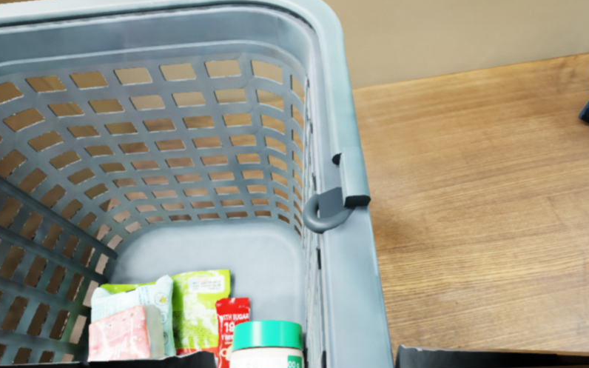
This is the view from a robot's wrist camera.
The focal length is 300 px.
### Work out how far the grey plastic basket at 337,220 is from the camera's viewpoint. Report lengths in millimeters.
about 100 millimeters

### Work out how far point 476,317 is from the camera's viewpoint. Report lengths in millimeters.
about 320 millimeters

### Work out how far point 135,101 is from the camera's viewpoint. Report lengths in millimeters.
about 545 millimeters

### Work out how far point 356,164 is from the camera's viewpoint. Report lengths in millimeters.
about 104 millimeters

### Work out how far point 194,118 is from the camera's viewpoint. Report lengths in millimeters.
about 564 millimeters

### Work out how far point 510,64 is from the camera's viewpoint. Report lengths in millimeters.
about 568 millimeters

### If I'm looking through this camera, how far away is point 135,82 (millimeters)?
about 516 millimeters

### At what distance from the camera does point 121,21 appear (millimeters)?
about 208 millimeters

